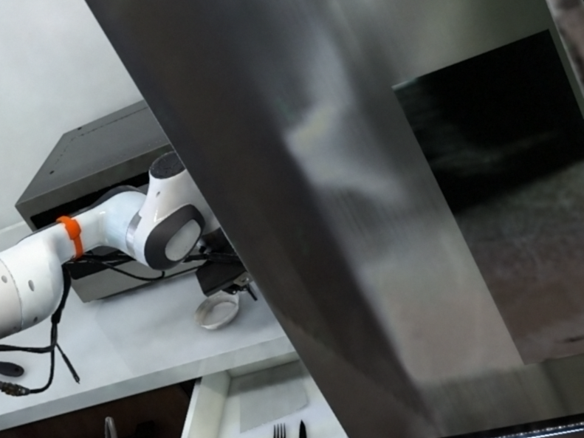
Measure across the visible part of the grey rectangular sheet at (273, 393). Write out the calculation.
Physical span ≈ 12.9 cm
Endpoints: (240, 407), (302, 383)
Apparent span = √((302 − 240)² + (407 − 383)²) = 66 px
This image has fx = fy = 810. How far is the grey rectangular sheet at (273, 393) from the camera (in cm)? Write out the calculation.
Depth = focal length × physical span ÷ apparent span = 810 × 12.9 ÷ 66 = 158.3 cm
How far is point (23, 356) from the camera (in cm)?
176.0
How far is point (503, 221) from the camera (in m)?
0.837
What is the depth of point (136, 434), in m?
1.533
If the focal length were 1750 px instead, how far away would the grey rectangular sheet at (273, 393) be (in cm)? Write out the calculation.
Depth = focal length × physical span ÷ apparent span = 1750 × 12.9 ÷ 66 = 342.0 cm
